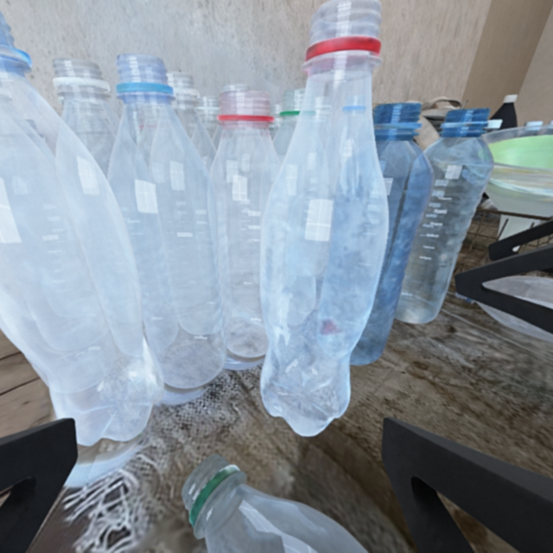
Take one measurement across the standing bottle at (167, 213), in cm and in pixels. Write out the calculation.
True span ≈ 20.9 cm
Endpoints: (127, 53), (209, 380)
Span in the image = √((209 - 127)² + (380 - 53)²) = 337 px
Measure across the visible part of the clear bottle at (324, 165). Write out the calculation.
True span ≈ 20.6 cm
Endpoints: (324, 2), (324, 428)
Span in the image = 428 - 2 = 426 px
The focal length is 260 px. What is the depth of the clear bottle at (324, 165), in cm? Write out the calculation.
Depth = focal length · true span / span in the image = 260 · 20.6 / 426 = 12.6 cm
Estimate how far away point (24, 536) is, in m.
0.061
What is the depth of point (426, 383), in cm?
21.9
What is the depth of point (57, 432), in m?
0.071
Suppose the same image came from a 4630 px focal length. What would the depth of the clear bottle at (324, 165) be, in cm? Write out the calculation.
Depth = focal length · true span / span in the image = 4630 · 20.6 / 426 = 223.9 cm
